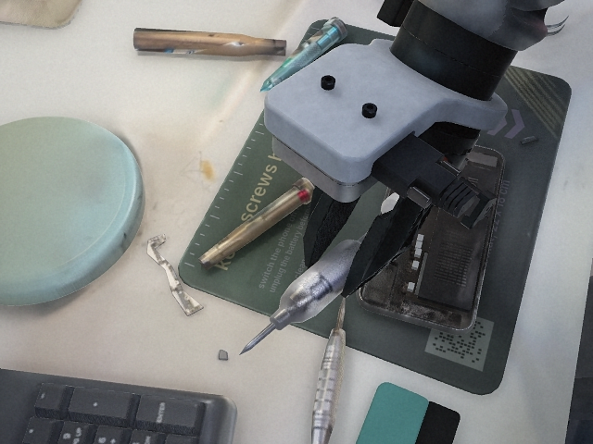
Prompt: Work out whether pixel (420, 303) or pixel (490, 13) is the more distant one.
Response: My answer is pixel (420, 303).

Prompt: distance camera the long silver screwdriver at (330, 401)
Measure in centimeters. Round it.
Response: Depth: 37 centimeters.

Prompt: From the camera's point of view, is the metal bracket strip at (176, 289) more than 70 centimeters away? Write 1 for yes and 0 for no.
Response: 0

